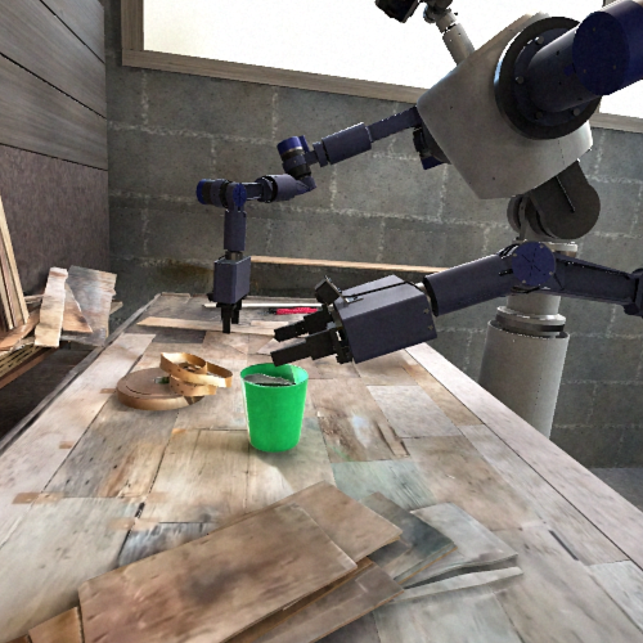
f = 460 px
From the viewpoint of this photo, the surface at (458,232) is 166.6cm away.
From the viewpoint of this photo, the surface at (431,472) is 51.7cm away.
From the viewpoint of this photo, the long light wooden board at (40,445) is 51.9cm away.
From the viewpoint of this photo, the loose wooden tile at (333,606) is 31.9cm away.
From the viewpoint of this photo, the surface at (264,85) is 144.7cm away.
